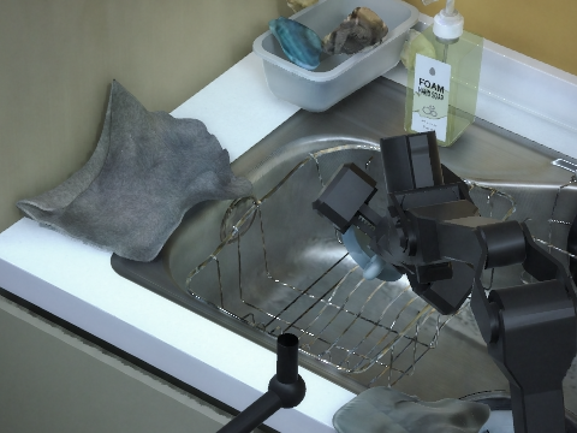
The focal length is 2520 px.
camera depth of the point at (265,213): 3.01 meters.
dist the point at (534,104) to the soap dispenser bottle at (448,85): 0.16 meters.
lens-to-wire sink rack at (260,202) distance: 2.90 meters.
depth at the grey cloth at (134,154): 2.89 meters.
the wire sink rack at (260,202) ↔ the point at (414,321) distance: 0.26 meters.
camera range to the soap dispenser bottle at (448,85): 2.92 meters.
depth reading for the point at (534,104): 3.04 meters.
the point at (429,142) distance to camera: 2.49 meters.
